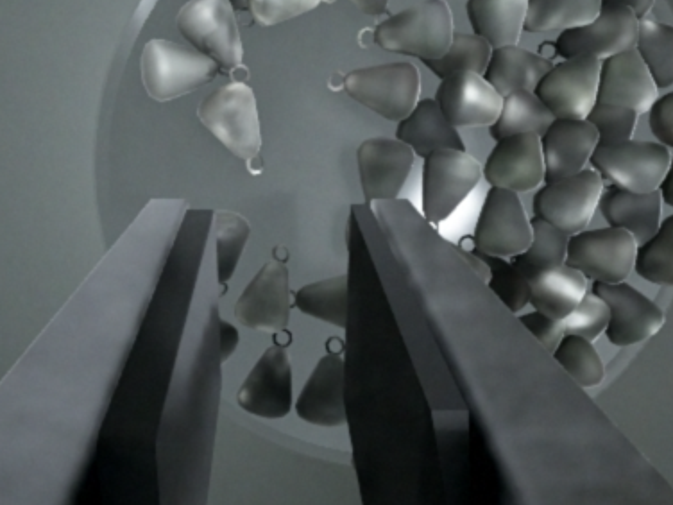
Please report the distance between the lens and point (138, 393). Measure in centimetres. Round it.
4 centimetres.

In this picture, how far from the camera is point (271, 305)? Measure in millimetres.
100 millimetres.

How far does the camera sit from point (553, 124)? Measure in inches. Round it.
4 inches.

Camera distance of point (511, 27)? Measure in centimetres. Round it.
10 centimetres.

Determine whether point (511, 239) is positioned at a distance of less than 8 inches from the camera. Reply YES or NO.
YES.

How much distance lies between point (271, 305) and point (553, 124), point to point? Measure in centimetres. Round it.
5 centimetres.

